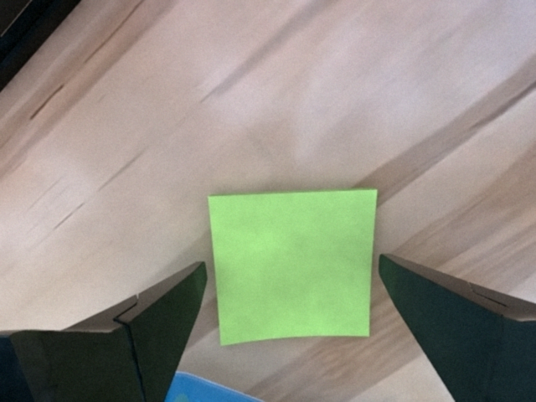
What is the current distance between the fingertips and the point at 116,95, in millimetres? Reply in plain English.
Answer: Straight-line range from the fingertips to the point at 116,95: 108 mm.
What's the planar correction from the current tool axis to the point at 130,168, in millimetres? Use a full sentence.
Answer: To line the gripper up with the point at 130,168 in its own frame, it should move 73 mm left and 47 mm up.
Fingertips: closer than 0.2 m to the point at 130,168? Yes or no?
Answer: Yes.
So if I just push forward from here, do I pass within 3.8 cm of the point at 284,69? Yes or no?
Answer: No.
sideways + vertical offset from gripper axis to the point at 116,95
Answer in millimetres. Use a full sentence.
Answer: Aligning the claw with the point at 116,95 in gripper coordinates takes 75 mm left and 78 mm up.
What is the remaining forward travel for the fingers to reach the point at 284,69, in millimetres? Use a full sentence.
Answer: The along-axis distance from the fingertips to the point at 284,69 works out to 7 mm.
